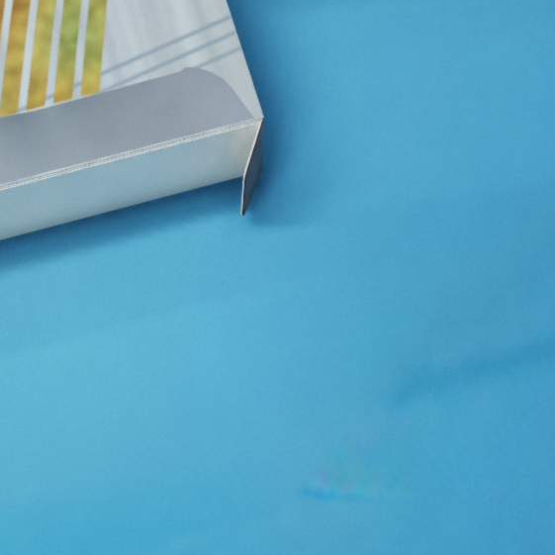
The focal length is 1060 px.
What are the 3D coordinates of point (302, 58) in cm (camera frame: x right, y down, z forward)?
(0.5, -4.7, 22.6)

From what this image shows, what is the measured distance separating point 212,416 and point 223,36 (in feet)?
0.238

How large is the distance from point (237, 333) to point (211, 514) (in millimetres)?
34

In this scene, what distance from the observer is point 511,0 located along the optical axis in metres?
0.232

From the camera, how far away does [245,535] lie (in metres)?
0.197

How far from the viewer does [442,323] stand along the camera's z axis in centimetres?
21.0

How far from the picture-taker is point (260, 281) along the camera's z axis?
21.1 cm

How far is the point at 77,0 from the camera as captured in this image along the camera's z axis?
20.0cm

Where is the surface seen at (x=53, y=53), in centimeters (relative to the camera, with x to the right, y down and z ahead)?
(-4.2, -4.2, 19.7)

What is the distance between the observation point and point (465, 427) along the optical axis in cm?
20.4

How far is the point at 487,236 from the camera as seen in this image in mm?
215

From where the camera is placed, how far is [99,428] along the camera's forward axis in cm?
20.2

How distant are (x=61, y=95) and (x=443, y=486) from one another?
0.332 feet

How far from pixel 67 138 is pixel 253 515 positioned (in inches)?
3.04

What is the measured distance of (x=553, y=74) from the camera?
22.6 centimetres

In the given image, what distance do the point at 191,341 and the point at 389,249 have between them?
0.143 ft

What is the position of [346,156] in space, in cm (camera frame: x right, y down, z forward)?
(1.4, -2.5, 22.0)

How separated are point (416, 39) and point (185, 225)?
0.213 feet
